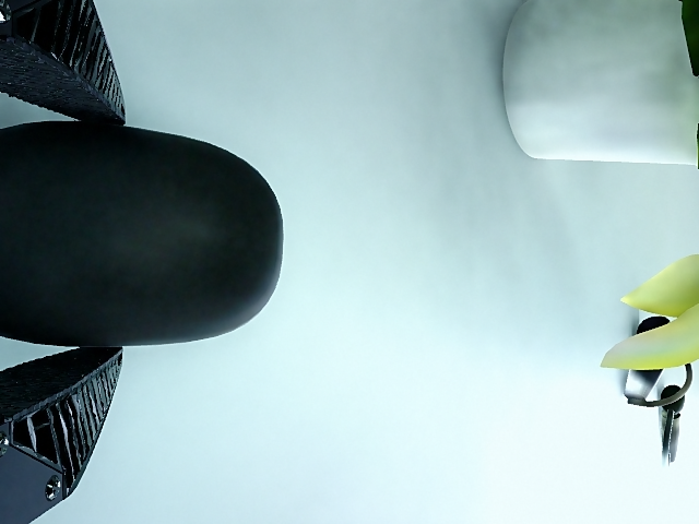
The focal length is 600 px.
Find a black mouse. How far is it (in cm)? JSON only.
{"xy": [102, 193], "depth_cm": 16.5}
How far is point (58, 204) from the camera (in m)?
0.156
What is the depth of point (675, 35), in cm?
35.6
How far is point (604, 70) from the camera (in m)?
0.389
